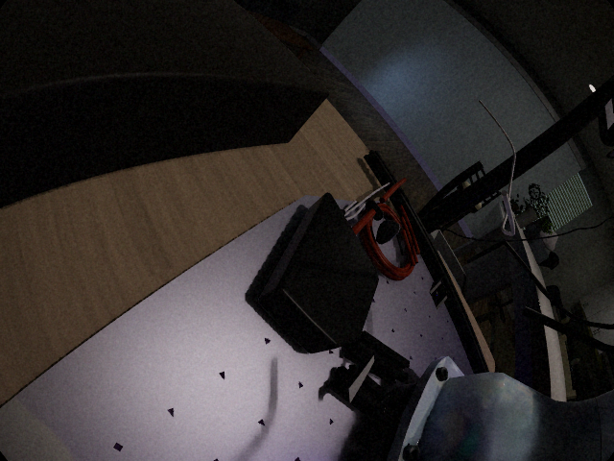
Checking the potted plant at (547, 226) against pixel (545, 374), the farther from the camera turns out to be the potted plant at (547, 226).
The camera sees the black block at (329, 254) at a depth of 19 cm.
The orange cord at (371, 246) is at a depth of 27 cm.
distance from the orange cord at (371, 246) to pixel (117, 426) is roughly 27 cm
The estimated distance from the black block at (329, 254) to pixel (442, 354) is 23 cm.
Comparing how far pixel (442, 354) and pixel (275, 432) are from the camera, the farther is pixel (442, 354).
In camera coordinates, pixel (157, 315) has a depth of 13 cm.
